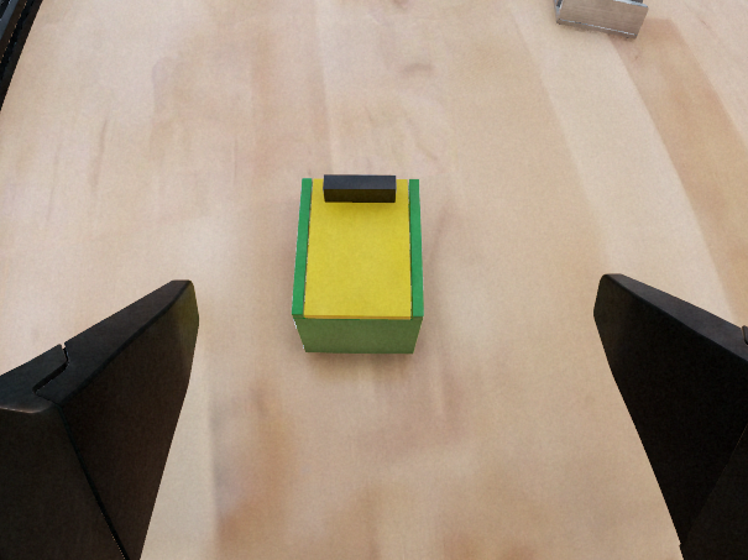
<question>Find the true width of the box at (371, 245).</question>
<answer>Probably around 34 millimetres.</answer>
